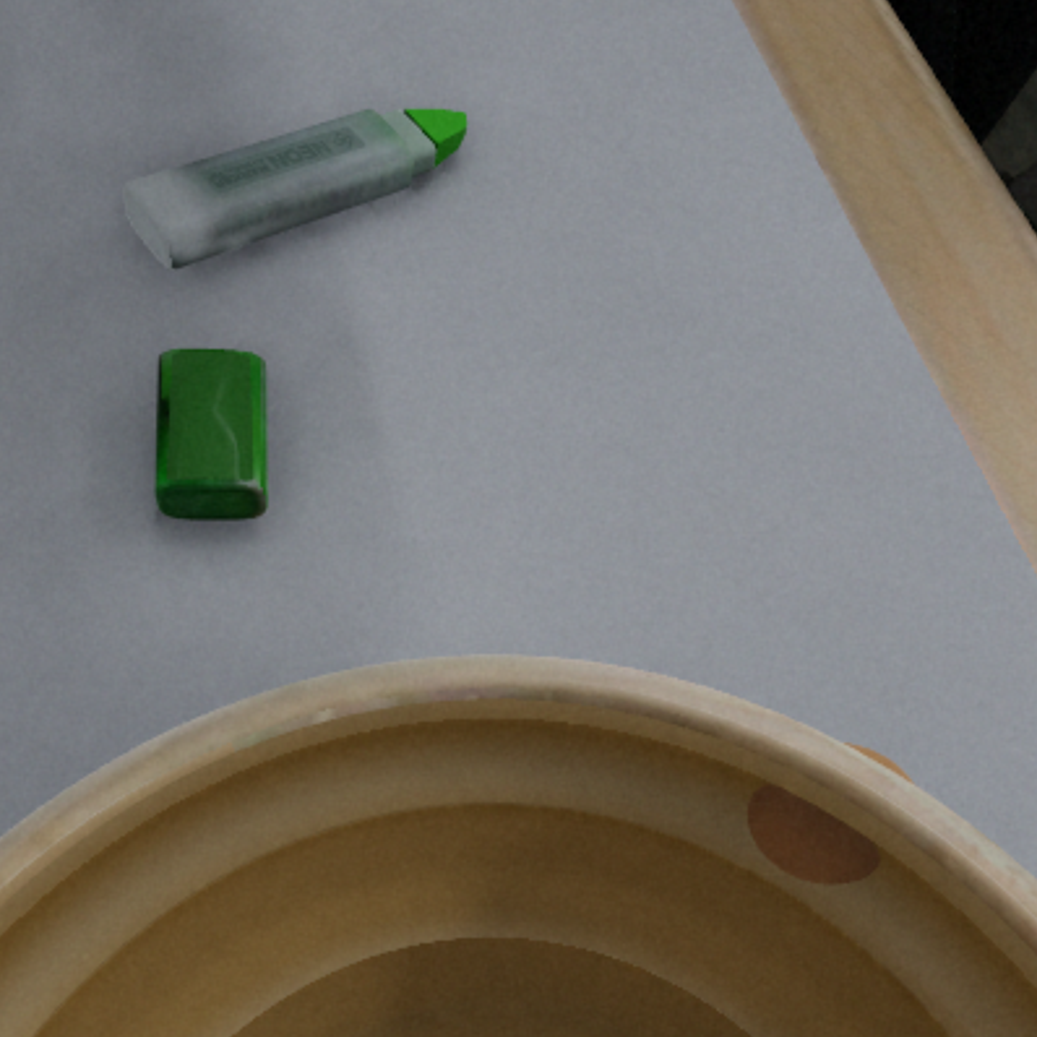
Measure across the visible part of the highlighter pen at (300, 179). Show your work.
True span ~ 2.4 cm
Edge pixels: (286, 133), (313, 220)
Span in pixels = sqrt((313 - 286)**2 + (220 - 133)**2) = 91 px
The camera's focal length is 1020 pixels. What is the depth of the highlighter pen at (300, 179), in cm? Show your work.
Depth = focal length * true span / span in pixels = 1020 * 2.4 / 91 = 26.9 cm
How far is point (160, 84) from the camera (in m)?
0.292
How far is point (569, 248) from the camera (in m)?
0.292
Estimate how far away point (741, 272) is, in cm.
30.1
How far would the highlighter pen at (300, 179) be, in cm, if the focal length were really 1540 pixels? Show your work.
Depth = focal length * true span / span in pixels = 1540 * 2.4 / 91 = 40.6 cm
